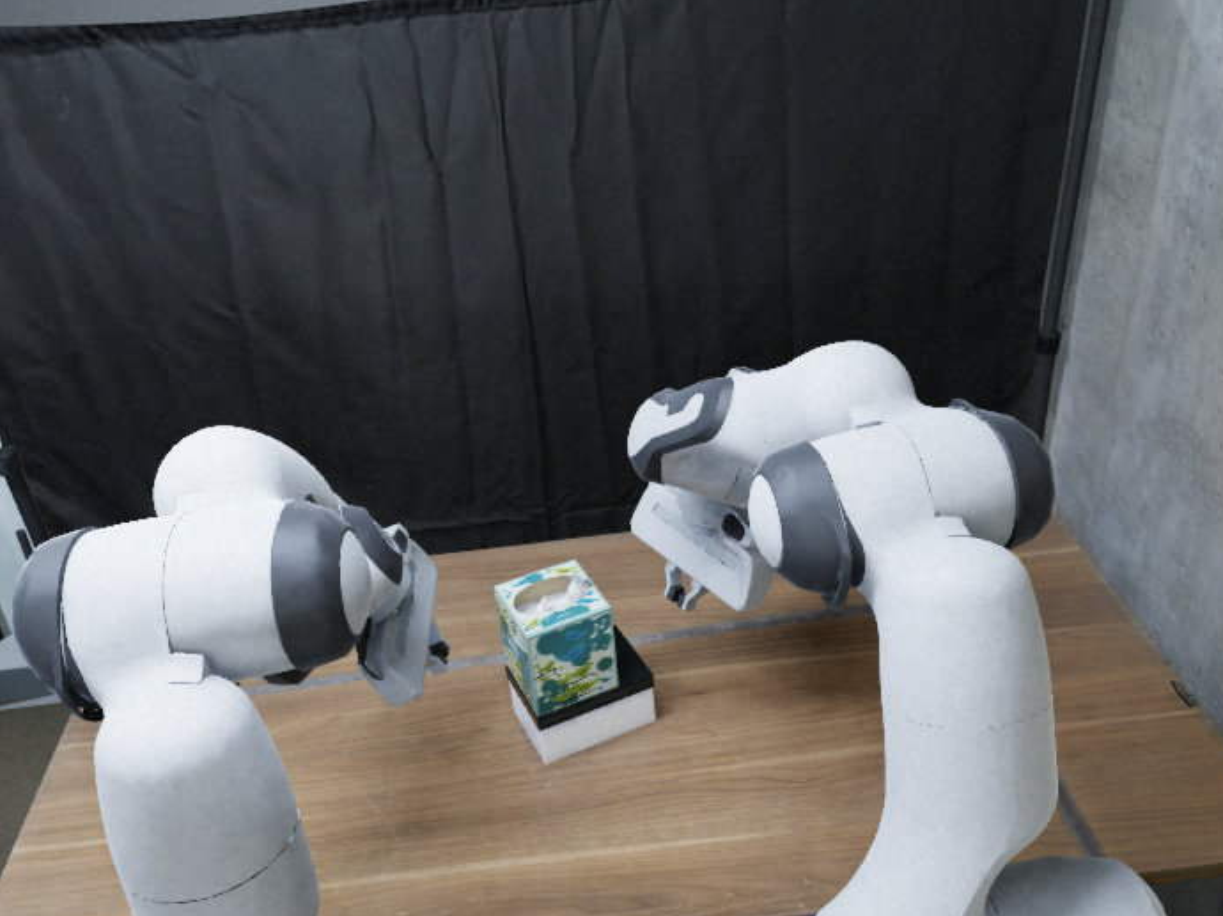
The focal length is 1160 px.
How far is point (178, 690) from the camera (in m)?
0.678
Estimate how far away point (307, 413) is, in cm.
170.7
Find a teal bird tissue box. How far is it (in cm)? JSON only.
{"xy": [587, 663], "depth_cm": 141.5}
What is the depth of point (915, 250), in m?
1.653
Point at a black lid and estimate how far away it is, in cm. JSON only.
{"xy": [631, 684], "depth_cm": 146.3}
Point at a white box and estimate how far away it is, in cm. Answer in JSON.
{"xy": [552, 737], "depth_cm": 144.9}
